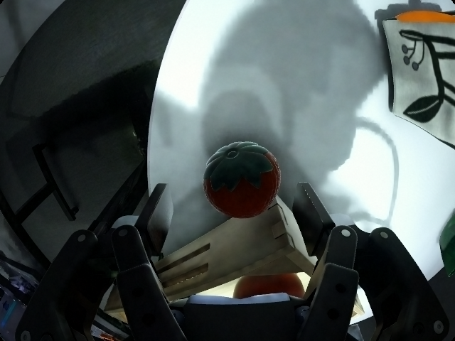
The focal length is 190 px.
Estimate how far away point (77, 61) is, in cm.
67.4
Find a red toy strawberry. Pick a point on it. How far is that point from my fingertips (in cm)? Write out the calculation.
Where the fingertips would meet: pixel (233, 189), depth ≈ 11.9 cm
Red toy strawberry: pixel (226, 182), depth ≈ 9.4 cm
Ahead = object depth − fingertip depth = 9.4 − 11.9 = -2.5 cm
Right of the fingertips ≈ -0.4 cm
Down from the fingertips ≈ -0.6 cm
Straight-line distance = √(ahead² + right² + down²) = √((-2.5)² + (-0.4)² + (-0.6)²) = 2.6 cm
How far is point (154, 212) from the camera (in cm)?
8.2
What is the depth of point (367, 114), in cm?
11.4
